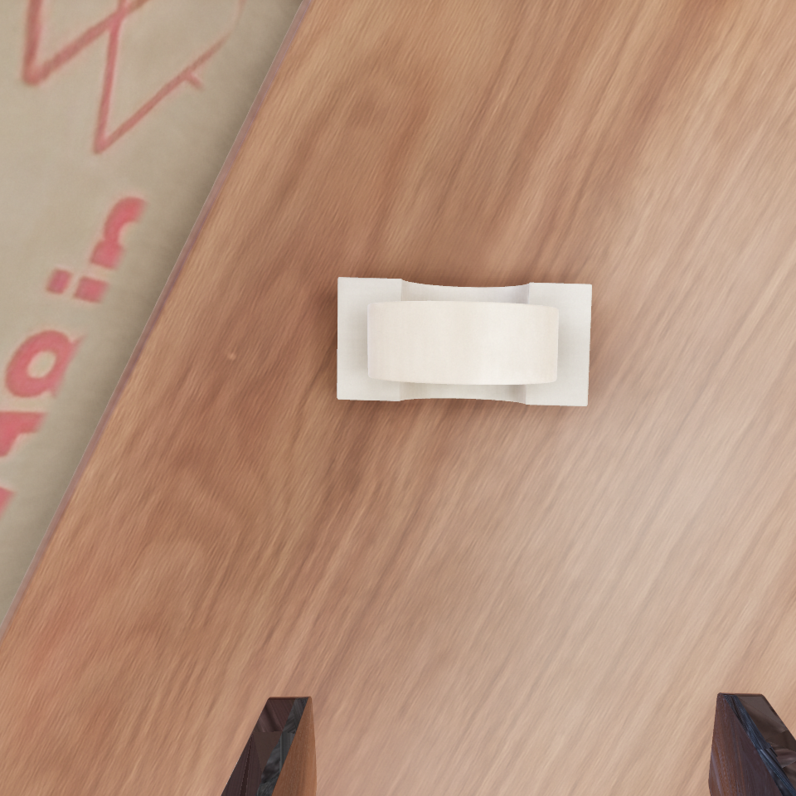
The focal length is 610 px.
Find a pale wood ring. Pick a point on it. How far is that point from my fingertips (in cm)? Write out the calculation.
Where the fingertips would meet: at (512, 709), depth: about 11.5 cm
Pale wood ring: at (437, 332), depth: about 11.2 cm
Forward = object depth - fingertip depth = 11.2 - 11.5 = -0.3 cm
Right of the fingertips: about -1.4 cm
Down from the fingertips: about -7.1 cm
Distance = sqrt(forward^2 + right^2 + down^2) = sqrt((-0.3)^2 + (-1.4)^2 + (-7.1)^2) = 7.2 cm
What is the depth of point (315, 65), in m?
0.169
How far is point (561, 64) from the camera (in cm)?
16.8
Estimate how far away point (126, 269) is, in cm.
18.0
